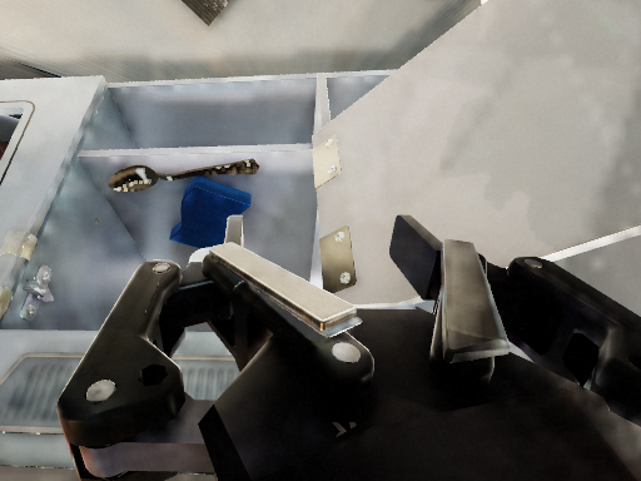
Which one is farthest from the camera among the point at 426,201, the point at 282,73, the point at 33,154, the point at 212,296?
the point at 282,73

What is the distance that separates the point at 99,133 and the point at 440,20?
15.84 inches

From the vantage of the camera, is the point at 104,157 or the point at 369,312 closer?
the point at 369,312

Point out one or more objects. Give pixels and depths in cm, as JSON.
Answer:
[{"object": "spoon", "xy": [119, 181], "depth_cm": 32.9}]

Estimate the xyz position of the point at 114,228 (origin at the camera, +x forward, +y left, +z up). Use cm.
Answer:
(38.3, 24.4, 1.4)

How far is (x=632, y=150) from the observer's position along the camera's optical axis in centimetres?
16.7

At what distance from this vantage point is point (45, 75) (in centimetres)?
41.8

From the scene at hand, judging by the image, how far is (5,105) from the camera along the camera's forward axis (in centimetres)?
32.9

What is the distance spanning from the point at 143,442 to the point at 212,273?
52mm

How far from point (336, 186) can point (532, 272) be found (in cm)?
17.0

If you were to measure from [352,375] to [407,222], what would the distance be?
0.100 meters

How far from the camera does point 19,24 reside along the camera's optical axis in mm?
364

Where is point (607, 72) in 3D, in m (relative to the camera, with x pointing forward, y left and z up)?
(0.186, -0.126, 0.076)

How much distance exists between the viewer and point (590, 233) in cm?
16.4

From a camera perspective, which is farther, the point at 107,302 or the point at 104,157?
the point at 107,302

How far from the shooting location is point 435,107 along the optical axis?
24.6 centimetres

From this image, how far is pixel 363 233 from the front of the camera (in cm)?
24.1

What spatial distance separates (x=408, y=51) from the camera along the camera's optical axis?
18.08 inches
